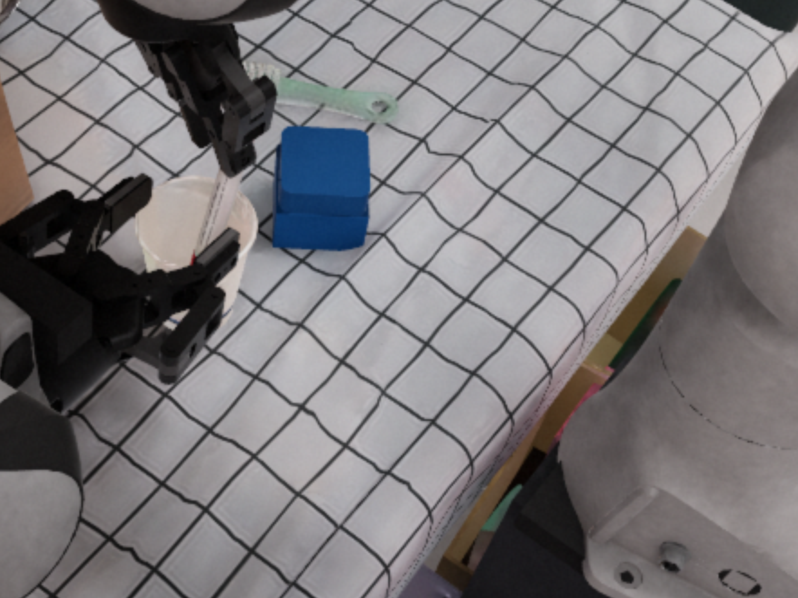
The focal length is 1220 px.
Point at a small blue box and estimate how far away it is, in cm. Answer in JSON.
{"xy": [331, 214], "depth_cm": 81.8}
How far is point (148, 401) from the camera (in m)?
0.782
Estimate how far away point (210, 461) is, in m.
0.758
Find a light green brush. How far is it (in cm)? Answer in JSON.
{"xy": [363, 105], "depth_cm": 91.9}
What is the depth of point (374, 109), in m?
0.923
